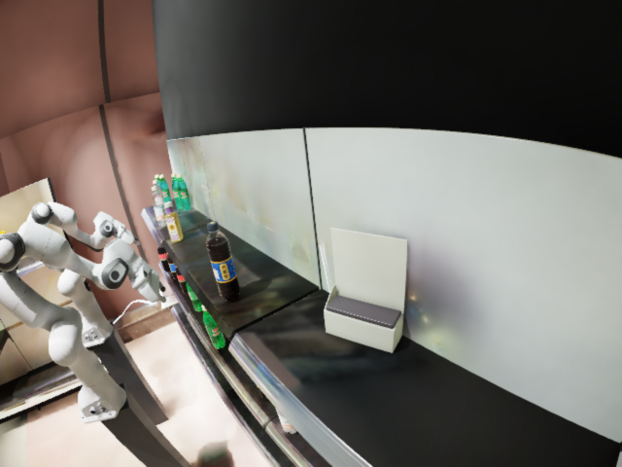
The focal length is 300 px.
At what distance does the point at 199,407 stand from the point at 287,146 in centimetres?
169.0

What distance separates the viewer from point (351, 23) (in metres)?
0.48

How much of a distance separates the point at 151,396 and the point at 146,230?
1377 millimetres

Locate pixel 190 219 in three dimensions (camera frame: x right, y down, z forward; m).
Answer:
(-0.682, -0.080, 1.610)

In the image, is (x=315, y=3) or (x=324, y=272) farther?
(x=324, y=272)

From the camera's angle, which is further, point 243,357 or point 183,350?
point 183,350

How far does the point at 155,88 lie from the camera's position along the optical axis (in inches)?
79.56

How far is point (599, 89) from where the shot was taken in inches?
8.51

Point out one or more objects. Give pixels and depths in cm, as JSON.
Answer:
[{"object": "water bottle", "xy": [159, 218], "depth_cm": 151.9}, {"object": "dark brown bottle", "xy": [218, 242], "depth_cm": 76.7}, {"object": "green bottle", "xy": [183, 197], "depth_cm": 172.7}, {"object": "white carton", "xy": [377, 302], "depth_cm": 64.5}]

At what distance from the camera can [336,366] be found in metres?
0.59

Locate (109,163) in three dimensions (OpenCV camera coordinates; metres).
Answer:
(-1.563, -0.539, 1.919)

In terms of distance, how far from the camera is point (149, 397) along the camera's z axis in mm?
1372

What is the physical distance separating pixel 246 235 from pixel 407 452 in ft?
3.28

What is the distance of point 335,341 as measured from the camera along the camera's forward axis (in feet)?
2.15

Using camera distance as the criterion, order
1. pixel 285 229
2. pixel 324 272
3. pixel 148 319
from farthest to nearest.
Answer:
1. pixel 148 319
2. pixel 285 229
3. pixel 324 272

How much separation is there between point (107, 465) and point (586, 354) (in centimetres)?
217.1

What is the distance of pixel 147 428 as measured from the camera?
881mm

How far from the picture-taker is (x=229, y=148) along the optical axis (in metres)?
1.08
